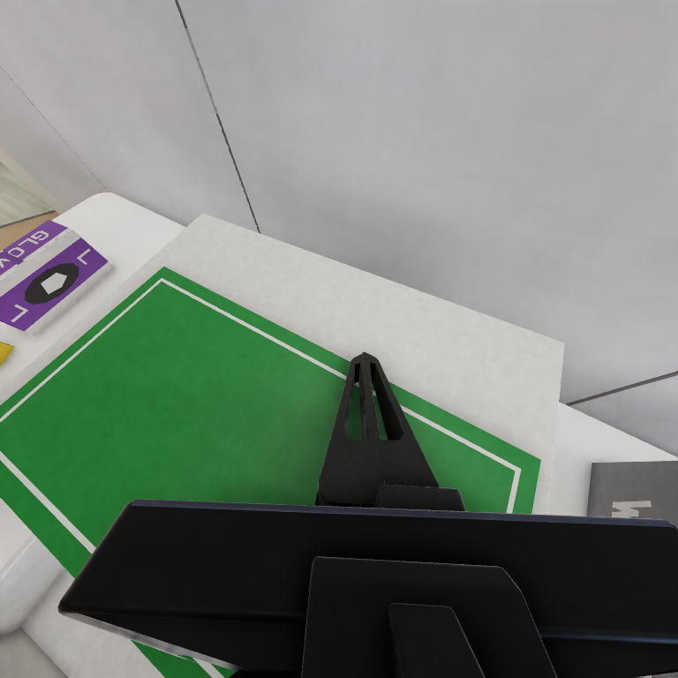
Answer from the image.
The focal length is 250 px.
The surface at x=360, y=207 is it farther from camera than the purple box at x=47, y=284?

No.

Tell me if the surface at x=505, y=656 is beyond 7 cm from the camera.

No.

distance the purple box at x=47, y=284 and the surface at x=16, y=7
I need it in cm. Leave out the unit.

26.2

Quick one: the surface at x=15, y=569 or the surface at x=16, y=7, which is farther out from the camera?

surface at x=16, y=7

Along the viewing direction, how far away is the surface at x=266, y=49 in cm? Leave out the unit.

15.5

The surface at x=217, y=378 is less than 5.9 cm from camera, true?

No.

